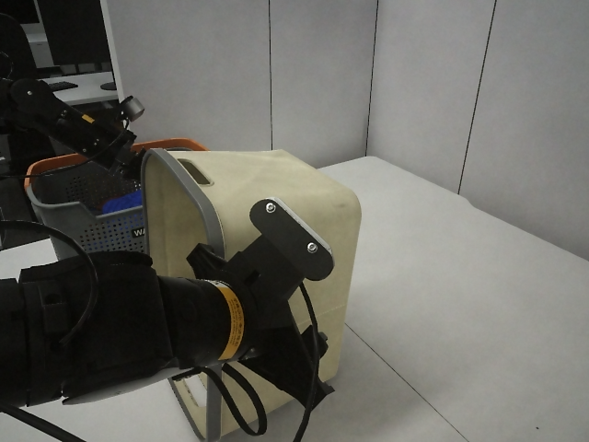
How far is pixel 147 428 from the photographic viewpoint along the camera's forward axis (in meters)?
0.61

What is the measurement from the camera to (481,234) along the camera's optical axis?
106.0cm

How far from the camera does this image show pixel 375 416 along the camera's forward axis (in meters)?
0.63

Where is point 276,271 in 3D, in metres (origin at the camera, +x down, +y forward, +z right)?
(0.034, 0.297, -0.012)

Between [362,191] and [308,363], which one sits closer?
[308,363]

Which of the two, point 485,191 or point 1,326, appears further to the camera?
point 485,191

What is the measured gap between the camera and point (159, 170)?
0.62m

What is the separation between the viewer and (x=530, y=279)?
90.4cm

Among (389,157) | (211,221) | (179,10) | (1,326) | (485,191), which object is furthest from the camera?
(389,157)

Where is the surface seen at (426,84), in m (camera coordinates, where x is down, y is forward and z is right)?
(-0.399, 1.276, 0.386)

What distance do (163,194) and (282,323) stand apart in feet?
1.26

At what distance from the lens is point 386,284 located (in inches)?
35.16

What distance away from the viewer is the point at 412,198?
48.37 inches

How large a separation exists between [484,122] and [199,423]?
99.7 cm

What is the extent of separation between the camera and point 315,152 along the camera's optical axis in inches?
56.46

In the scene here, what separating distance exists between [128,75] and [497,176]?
3.185ft

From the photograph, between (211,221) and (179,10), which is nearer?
(211,221)

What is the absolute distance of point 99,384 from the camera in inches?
7.65

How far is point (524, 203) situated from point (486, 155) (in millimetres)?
162

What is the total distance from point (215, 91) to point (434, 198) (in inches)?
26.26

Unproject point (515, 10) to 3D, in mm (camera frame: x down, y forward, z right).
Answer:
(-484, 1006, 510)

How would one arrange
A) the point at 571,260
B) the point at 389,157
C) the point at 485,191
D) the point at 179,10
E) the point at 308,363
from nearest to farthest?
the point at 308,363, the point at 571,260, the point at 179,10, the point at 485,191, the point at 389,157

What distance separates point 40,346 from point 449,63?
4.069ft
